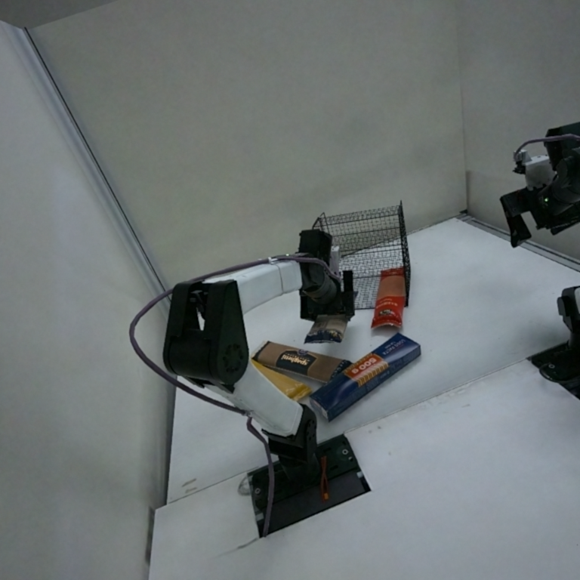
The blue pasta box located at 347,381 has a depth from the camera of 79 cm.
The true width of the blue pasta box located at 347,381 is 7 cm.
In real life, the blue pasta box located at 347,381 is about 28 cm long.
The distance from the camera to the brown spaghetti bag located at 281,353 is 95 cm.
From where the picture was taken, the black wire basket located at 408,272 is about 112 cm away.
